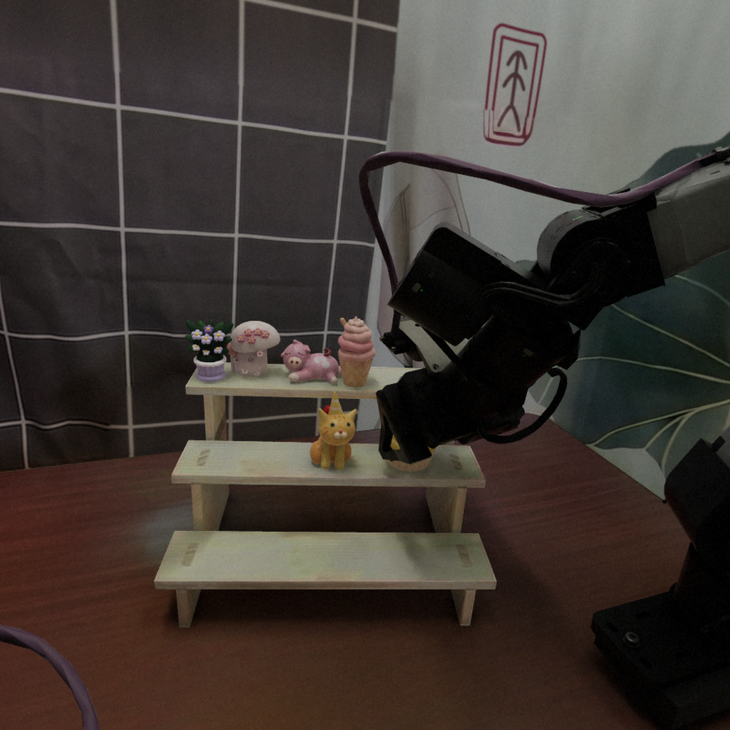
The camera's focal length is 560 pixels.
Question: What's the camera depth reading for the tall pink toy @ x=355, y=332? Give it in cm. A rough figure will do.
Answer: As far as I can tell, the tall pink toy @ x=355, y=332 is 55 centimeters from the camera.

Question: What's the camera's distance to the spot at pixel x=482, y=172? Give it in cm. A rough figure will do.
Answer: From the lens, the spot at pixel x=482, y=172 is about 28 centimeters away.

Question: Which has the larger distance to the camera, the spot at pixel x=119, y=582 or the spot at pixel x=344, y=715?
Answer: Checking the spot at pixel x=119, y=582 against the spot at pixel x=344, y=715, the farther from the camera turns out to be the spot at pixel x=119, y=582.

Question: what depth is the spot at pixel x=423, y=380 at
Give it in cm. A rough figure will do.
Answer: Relative to the camera, the spot at pixel x=423, y=380 sits at a depth of 46 centimeters.

